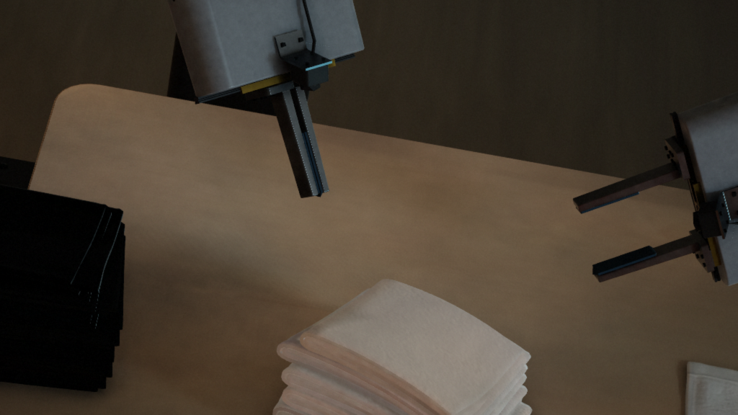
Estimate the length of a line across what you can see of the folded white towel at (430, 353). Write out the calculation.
Physical size ≈ 14.8 cm
Opposite edges: (344, 307), (501, 392)
Apparent size = √((501 − 344)² + (392 − 307)²) = 179 px
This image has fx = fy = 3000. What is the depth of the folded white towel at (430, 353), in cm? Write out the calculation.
Distance = focal length × physical size / apparent size = 3000 × 14.8 / 179 = 248.0 cm
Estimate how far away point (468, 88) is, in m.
4.291
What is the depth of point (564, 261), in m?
2.744
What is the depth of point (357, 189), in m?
2.781
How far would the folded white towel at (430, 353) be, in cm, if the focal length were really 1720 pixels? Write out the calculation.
Distance = focal length × physical size / apparent size = 1720 × 14.8 / 179 = 142.2 cm
